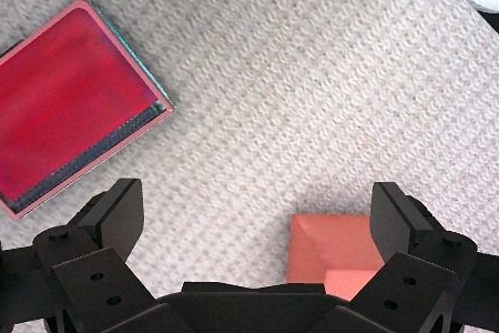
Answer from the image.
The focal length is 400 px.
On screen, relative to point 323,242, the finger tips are higher.
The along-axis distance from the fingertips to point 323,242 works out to 7.8 cm.
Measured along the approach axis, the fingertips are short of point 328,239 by 8.2 cm.
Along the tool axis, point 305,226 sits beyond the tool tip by 9.6 cm.
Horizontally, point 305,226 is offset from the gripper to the right.
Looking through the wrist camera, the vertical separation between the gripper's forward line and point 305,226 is 6.7 cm down.
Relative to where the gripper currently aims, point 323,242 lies 4.0 cm to the right and 6.7 cm down.
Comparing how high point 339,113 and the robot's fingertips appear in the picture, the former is higher.
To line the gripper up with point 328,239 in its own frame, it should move 4.4 cm to the right and 6.7 cm down.
